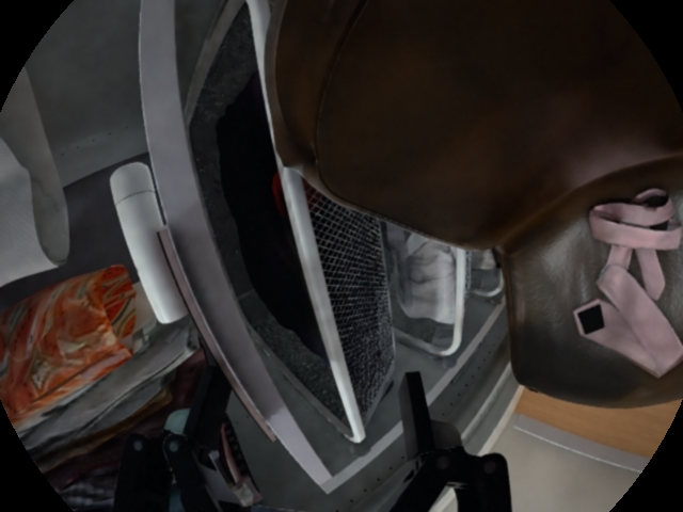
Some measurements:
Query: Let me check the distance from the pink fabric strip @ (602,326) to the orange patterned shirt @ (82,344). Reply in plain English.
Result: That's roughly 710 millimeters.
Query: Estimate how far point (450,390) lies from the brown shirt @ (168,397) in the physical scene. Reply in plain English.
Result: About 542 millimeters, straight-line.
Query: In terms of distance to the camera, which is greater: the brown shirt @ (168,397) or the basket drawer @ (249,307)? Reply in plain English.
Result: The basket drawer is the more distant one.
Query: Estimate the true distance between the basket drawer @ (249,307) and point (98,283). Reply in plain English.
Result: Estimated: 361 millimeters.
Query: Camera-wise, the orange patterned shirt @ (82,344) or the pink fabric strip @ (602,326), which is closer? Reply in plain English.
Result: Pretty sure it's the orange patterned shirt.
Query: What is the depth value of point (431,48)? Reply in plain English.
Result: The camera is 54 millimeters from point (431,48).
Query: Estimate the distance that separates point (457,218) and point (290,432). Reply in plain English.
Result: Around 204 millimeters.
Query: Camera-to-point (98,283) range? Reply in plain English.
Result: Roughly 198 millimeters from the viewpoint.
